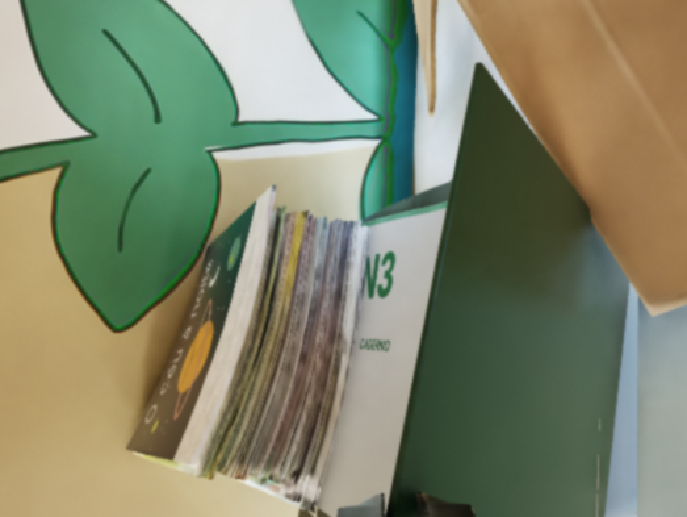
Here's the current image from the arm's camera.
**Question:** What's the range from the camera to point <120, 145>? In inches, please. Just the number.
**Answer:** 26.4

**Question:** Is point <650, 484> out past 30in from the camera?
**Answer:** No.

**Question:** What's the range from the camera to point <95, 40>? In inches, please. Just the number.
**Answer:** 26.4

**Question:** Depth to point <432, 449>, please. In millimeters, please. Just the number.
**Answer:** 233

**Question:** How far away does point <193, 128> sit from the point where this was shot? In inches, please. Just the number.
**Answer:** 27.6

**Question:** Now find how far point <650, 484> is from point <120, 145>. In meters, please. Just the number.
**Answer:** 0.534

